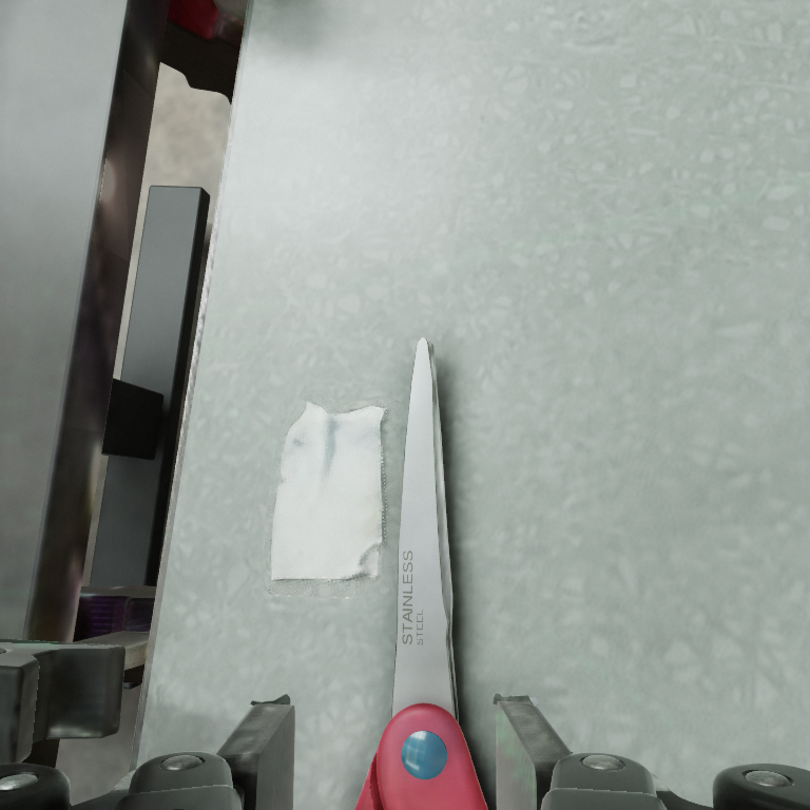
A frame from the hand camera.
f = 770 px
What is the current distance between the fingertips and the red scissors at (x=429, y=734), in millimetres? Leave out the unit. 21
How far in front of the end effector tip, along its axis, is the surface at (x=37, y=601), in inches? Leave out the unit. 1.4
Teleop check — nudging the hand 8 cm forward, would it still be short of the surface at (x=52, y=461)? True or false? False.
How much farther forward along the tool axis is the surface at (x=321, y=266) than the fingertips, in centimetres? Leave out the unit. 3.3
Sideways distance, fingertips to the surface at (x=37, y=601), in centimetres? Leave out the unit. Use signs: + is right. -8.4
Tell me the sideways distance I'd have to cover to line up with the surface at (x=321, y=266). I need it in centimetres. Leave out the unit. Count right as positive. -1.9
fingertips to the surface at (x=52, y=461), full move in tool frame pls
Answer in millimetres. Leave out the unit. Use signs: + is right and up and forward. (-82, 57, 34)
